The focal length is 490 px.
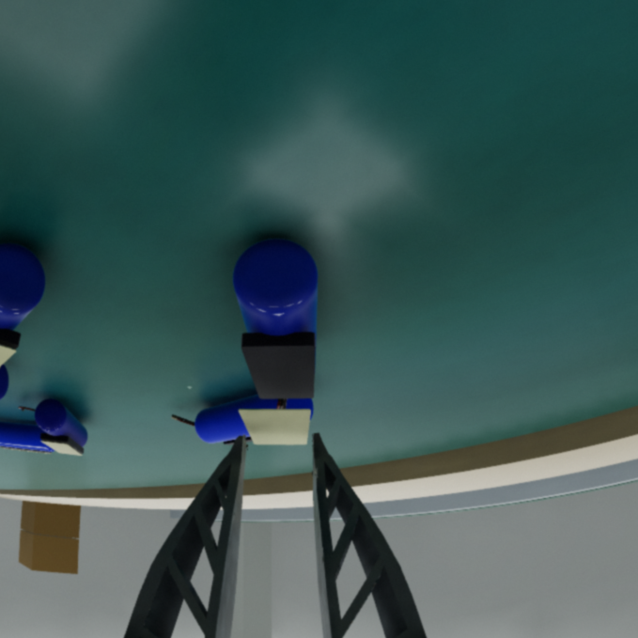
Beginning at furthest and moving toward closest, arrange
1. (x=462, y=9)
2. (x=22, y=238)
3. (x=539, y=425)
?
(x=539, y=425) > (x=22, y=238) > (x=462, y=9)

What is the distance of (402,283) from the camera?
0.410 feet

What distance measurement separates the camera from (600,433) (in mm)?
312

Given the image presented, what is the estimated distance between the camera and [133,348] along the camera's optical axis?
6.40 inches

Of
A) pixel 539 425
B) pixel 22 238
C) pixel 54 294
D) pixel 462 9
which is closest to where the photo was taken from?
pixel 462 9

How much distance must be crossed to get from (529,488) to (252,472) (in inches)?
63.47

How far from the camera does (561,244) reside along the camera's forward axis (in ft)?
0.355

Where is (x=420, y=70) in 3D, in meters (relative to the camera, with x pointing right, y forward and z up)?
(0.015, 0.064, 0.036)

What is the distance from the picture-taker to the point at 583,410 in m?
0.289

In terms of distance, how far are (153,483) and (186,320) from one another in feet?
2.029

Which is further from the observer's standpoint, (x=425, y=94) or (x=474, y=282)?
(x=474, y=282)

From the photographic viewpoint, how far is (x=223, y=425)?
0.703 ft

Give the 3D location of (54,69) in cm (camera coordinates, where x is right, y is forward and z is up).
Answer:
(-3.9, 5.9, 3.7)

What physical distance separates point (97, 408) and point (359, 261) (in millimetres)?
194

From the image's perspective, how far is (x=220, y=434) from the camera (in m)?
0.218

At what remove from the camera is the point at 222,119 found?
2.85 inches

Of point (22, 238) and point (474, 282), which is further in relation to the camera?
point (474, 282)

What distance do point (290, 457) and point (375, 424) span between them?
13.8 centimetres

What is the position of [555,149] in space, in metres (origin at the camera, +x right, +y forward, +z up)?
(0.043, 0.079, 0.030)

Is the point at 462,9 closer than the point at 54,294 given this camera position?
Yes

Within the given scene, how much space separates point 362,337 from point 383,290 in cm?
3.3

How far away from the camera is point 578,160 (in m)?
0.081

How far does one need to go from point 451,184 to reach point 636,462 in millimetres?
1857
